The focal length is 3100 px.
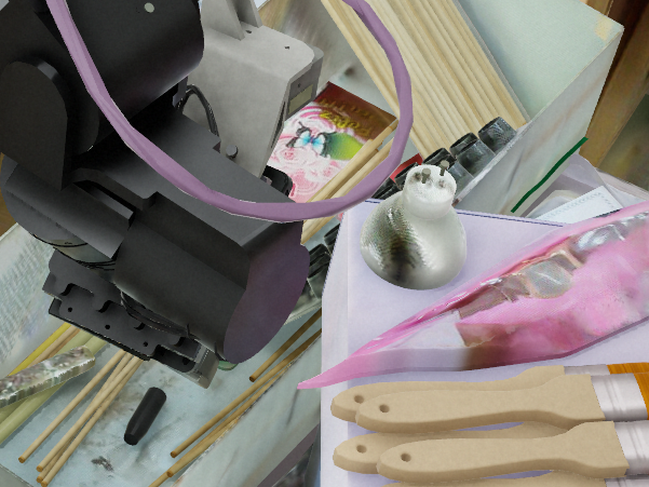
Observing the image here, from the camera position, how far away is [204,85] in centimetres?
137.5

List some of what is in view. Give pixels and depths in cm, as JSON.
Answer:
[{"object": "mottled rectangular bar", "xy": [17, 388], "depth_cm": 147.8}, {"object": "black pen cap", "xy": [144, 424], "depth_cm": 147.7}, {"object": "black rack", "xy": [467, 158], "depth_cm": 153.0}, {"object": "small paint brush", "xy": [598, 445], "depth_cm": 128.4}, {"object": "tan stick", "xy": [67, 410], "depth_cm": 148.6}, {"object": "pale glue stick", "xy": [25, 413], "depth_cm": 147.9}]

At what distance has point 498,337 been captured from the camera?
1322 millimetres

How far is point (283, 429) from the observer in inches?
57.44

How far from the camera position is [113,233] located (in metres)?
1.26

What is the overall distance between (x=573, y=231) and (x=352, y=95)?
329 mm

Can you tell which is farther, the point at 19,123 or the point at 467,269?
the point at 467,269

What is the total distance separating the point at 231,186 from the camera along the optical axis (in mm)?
1249

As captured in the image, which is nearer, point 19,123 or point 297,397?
point 19,123

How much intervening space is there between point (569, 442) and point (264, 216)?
6.89 inches

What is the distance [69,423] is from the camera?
4.877 feet

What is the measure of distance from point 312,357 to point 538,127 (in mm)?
208

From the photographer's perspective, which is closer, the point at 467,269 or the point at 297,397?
the point at 467,269

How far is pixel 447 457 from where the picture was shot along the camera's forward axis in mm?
1265

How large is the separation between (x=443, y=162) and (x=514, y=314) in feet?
0.24

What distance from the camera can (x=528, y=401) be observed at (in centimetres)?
129.3

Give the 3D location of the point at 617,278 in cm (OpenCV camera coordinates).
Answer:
(12.8, 1.5, 135.9)

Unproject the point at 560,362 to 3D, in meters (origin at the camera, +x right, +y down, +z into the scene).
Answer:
(0.102, 0.051, 1.336)
